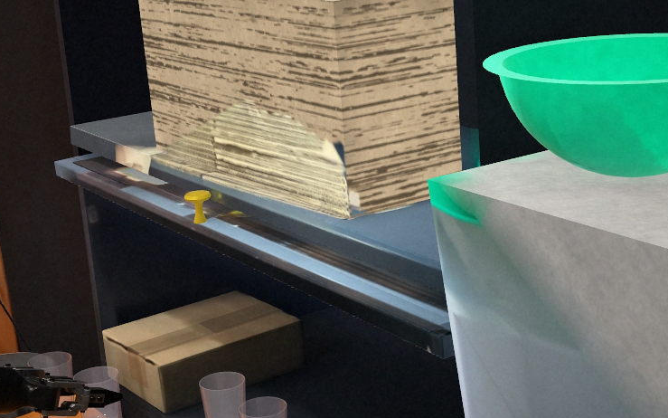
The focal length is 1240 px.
**Give me the range from the camera to the green basin at pixel [616, 113]. Give it in meters. A rough figure will do.**
0.68

**Please estimate how far the brown cardboard box at pixel [158, 346] lies from the green basin at pixel [616, 113]. Give it in meters. A rough figure will do.**
0.94

**At what distance from the camera does the brown cardboard box at pixel [158, 346] appear? Give it in meters. A rough figure will do.**
1.51

**From where the camera is, is pixel [257, 71] the more distant one compared to pixel [155, 322]?**
no

**In terms of distance from the camera, does pixel [230, 338] exceed pixel [388, 198]?**
yes

